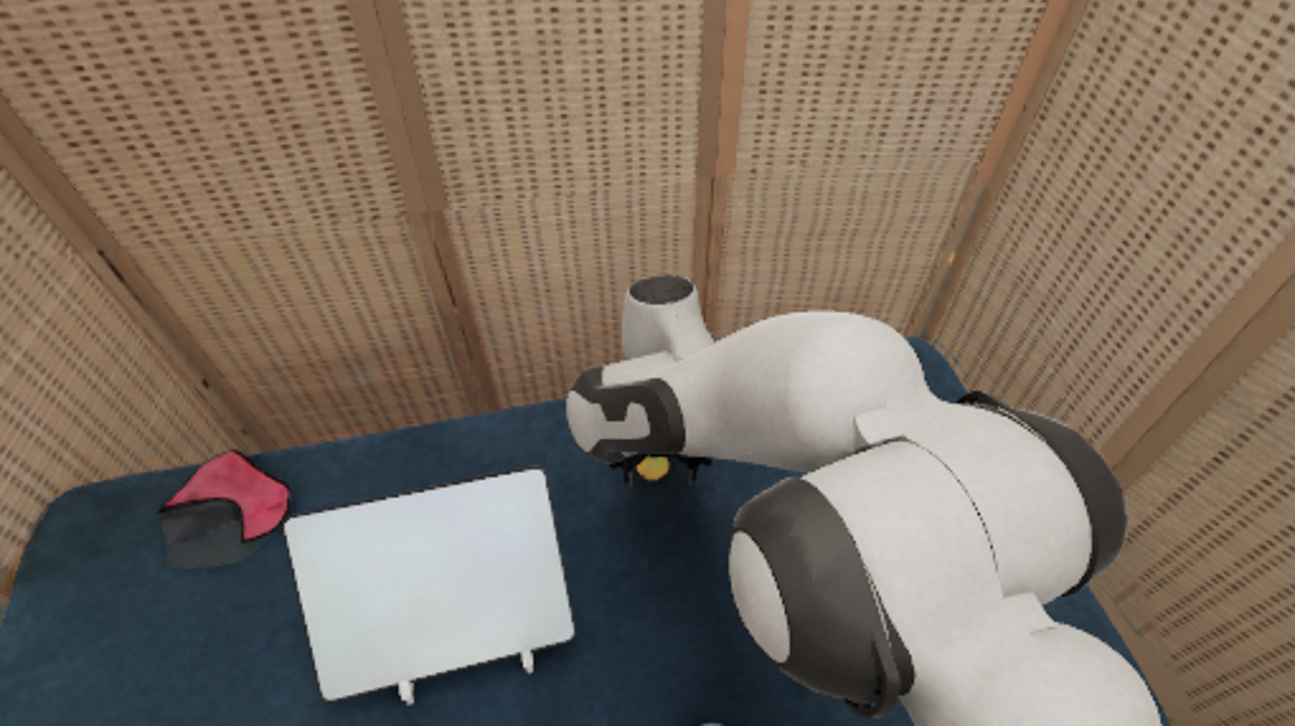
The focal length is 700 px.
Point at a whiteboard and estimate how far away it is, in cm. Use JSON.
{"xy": [354, 569], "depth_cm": 81.4}
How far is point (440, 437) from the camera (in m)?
1.09
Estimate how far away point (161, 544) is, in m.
0.97
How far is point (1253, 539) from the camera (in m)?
1.02
